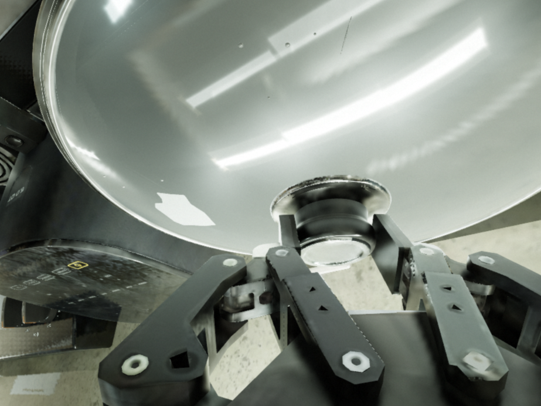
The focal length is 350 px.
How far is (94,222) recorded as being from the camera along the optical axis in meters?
0.32

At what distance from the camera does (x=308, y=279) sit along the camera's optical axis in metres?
0.10

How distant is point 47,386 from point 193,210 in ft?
2.44

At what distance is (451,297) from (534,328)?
0.114 feet

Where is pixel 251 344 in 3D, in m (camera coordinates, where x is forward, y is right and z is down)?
(0.464, -0.025, 0.190)

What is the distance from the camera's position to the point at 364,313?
98 millimetres

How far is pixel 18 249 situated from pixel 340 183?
0.31 m

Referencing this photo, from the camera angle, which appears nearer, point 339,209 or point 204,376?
point 204,376

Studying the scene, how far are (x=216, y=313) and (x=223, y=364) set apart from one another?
397 mm

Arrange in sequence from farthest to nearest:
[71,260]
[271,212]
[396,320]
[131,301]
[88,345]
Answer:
[88,345], [131,301], [71,260], [271,212], [396,320]

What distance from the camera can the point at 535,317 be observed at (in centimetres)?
10.2

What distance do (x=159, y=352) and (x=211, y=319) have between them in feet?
0.08

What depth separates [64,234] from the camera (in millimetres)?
309

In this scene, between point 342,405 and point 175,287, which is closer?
point 342,405

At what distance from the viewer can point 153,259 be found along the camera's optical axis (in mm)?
340

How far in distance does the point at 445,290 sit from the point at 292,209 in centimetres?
8.8

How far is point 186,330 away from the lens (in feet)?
0.28

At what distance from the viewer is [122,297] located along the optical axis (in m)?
0.43

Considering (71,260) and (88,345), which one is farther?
(88,345)

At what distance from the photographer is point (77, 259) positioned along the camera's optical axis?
0.33m

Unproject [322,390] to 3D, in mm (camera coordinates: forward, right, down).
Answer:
(73, 11, 40)

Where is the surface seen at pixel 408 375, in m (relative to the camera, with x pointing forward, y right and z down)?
(0.076, 0.031, 0.038)

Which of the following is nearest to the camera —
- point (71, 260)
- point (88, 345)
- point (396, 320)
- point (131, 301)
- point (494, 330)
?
point (396, 320)
